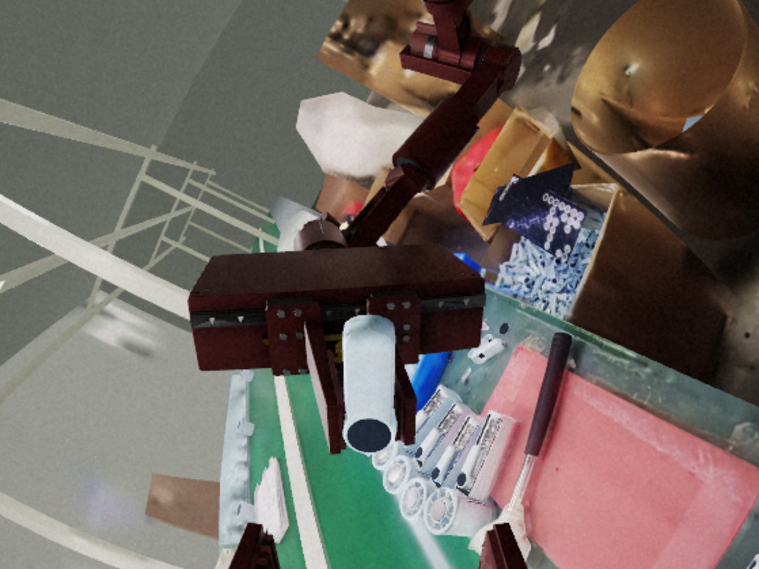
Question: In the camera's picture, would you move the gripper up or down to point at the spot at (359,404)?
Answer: up

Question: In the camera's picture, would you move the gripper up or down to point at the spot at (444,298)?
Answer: up

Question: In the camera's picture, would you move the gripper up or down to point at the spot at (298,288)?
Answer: up

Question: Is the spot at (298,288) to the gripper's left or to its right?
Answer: left

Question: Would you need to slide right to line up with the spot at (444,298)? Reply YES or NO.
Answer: YES.

